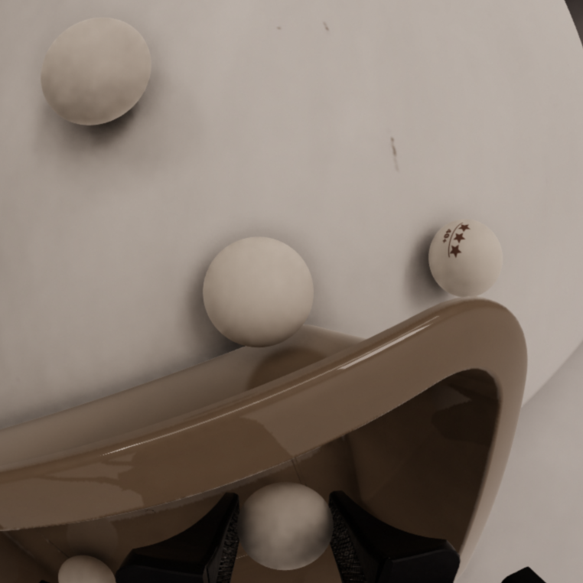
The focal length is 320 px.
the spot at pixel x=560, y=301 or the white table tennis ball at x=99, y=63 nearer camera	the white table tennis ball at x=99, y=63
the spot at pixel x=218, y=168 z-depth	0.12 meters
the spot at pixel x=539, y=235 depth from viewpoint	0.21 meters
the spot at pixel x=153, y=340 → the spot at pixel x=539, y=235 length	0.28 meters
